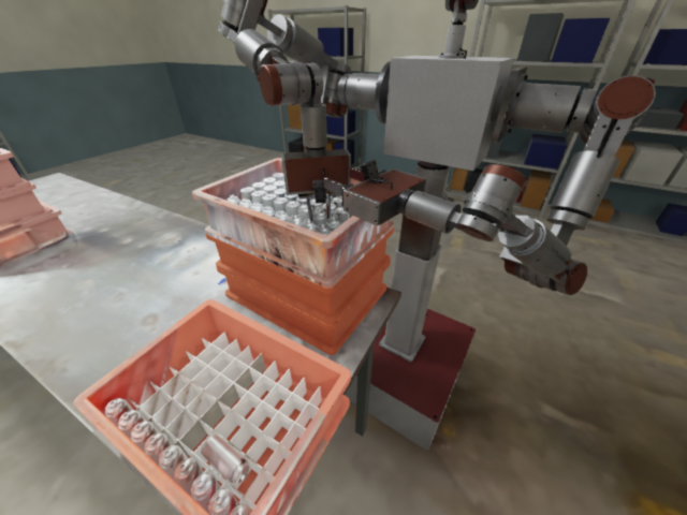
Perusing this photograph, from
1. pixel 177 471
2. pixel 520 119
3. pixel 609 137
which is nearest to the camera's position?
pixel 177 471

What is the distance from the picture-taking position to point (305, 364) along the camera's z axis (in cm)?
68.3

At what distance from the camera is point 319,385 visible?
2.297 ft

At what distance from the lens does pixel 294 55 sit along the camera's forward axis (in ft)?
2.785

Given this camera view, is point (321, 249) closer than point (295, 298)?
Yes

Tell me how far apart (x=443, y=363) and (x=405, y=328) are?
0.271m

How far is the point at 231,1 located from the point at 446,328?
1.528 m

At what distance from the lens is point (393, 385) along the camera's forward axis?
1319 mm

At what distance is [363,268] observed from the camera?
81.8 cm

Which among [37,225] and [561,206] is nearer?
[561,206]

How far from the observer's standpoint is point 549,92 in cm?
70.7

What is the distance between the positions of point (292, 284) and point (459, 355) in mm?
1050

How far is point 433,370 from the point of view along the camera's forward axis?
54.26 inches

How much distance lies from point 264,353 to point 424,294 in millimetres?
699

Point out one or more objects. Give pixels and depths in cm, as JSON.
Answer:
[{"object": "white divider grid", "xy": [196, 385], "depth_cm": 67.6}, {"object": "plastic tray", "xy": [334, 249], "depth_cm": 64.4}]

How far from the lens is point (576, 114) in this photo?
27.15 inches

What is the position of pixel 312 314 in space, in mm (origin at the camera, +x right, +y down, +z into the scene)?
(-76, 144, 751)

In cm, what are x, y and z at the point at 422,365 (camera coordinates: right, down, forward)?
(36.8, 50.3, 140.1)
